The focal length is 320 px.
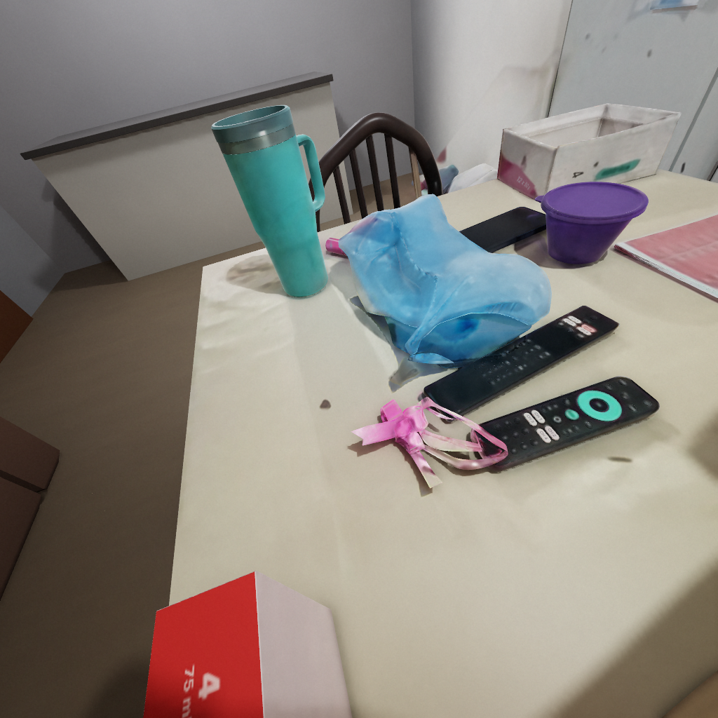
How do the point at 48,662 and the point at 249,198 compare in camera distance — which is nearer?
the point at 249,198

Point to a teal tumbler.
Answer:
(273, 177)

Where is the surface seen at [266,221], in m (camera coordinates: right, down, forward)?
(-0.124, -0.183, 0.422)

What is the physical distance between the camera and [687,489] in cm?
24.5

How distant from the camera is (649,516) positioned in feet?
0.779

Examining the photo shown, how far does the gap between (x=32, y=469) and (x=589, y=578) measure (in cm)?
177.4

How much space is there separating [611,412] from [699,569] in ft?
0.380

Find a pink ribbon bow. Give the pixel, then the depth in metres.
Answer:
(393, 418), 0.308 metres

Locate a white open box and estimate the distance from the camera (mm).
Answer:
(591, 153), 556 mm

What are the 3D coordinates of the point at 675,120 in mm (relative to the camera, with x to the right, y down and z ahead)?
(547, -411, 548)

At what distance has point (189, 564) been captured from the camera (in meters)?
0.268

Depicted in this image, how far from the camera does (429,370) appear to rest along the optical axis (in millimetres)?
369

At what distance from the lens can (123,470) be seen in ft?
4.238

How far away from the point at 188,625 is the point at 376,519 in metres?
0.168

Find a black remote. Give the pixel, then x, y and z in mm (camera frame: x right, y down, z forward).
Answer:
(553,339), at (217, -22, 354)

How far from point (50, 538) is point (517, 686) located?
1.604 metres

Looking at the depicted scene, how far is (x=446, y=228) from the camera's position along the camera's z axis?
18.70 inches

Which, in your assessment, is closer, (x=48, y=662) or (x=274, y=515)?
(x=274, y=515)

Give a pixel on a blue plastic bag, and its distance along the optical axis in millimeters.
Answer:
(392, 249), 450 millimeters

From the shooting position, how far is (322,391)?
14.74 inches

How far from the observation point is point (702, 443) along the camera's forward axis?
26.6 centimetres

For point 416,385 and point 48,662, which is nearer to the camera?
point 416,385
